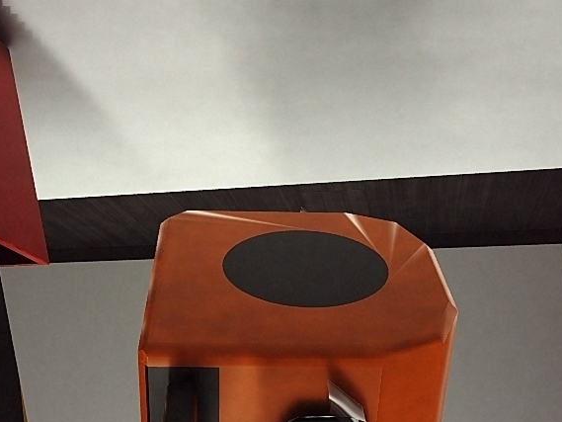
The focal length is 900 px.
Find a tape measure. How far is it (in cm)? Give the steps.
Position in the image: (275, 348)
Opposite edges: (139, 389), (446, 391)
Apparent size = sqrt((446 - 139)**2 + (391 - 389)**2) = 307 px
Physical size ~ 4.4 cm
Depth = focal length * physical size / apparent size = 900 * 4.4 / 307 = 12.9 cm
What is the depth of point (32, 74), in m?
0.304
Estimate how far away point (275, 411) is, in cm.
12.4
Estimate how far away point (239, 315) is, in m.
0.126
